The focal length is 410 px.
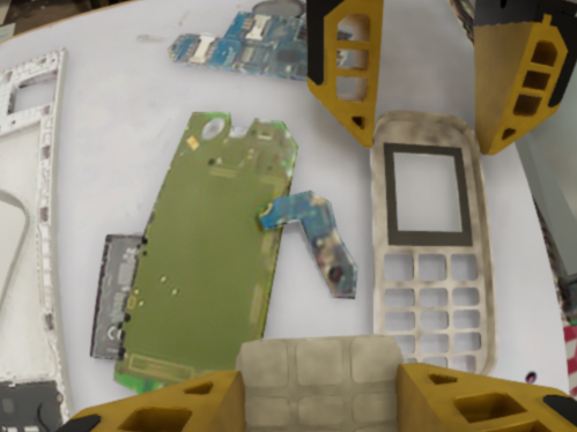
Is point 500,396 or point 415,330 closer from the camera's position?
point 500,396

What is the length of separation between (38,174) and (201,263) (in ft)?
0.309

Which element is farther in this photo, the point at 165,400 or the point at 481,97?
the point at 481,97

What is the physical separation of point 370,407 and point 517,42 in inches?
5.32

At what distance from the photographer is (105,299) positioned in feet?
0.502

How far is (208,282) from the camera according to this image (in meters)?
0.153

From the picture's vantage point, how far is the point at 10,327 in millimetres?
150

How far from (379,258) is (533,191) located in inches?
4.38

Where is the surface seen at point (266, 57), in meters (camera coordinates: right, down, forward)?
(-0.011, -0.077, 0.189)

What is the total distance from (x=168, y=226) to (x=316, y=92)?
7.8 centimetres

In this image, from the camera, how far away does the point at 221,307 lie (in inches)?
5.91

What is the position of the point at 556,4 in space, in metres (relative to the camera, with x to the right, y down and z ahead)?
(0.094, -0.074, 0.108)

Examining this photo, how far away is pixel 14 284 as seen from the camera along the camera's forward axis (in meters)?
0.156

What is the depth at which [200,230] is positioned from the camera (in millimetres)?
160

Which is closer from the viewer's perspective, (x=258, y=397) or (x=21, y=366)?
(x=258, y=397)

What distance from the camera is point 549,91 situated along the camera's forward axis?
132 mm

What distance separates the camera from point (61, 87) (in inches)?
7.42
